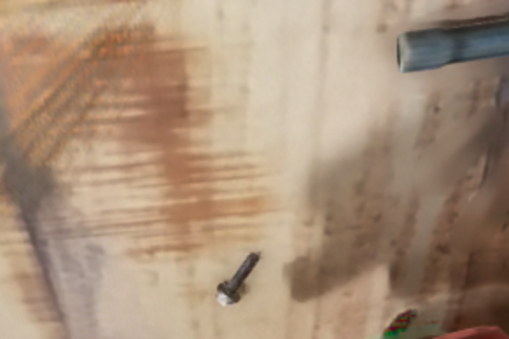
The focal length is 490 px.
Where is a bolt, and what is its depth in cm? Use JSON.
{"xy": [228, 290], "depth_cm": 22.7}
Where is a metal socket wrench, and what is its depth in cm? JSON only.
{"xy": [502, 34], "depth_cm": 16.2}
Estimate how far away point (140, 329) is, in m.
0.25
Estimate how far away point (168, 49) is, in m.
0.18
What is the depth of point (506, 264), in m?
0.23
